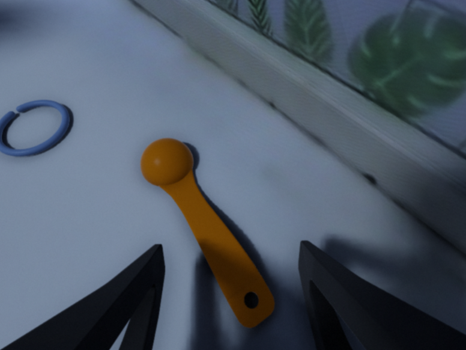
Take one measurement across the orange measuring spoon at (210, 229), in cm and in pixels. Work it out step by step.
Actual size ≈ 10.3 cm
Endpoints: (152, 141), (267, 316)
Size in the image = √((267 − 152)² + (316 − 141)²) = 209 px
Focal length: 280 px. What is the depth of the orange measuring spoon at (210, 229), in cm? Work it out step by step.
Distance from the camera = focal length × actual size / size in the image = 280 × 10.3 / 209 = 13.8 cm
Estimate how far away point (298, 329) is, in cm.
11.9
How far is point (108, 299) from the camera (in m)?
0.069
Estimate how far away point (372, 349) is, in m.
0.060
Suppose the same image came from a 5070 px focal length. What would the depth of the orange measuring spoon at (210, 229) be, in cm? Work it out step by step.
Distance from the camera = focal length × actual size / size in the image = 5070 × 10.3 / 209 = 249.9 cm
